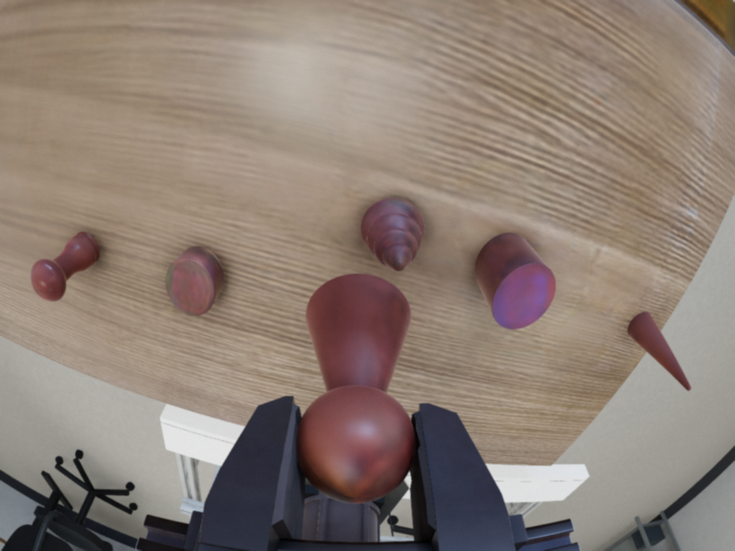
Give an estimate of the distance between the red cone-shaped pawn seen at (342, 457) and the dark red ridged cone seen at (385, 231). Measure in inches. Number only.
4.7
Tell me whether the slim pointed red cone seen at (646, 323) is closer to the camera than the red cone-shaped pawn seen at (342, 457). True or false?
False
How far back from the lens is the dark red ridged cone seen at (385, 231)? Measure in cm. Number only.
17.9
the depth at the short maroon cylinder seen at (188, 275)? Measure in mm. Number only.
207
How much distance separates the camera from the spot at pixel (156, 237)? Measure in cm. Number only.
21.4
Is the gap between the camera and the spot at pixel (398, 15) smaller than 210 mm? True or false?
True
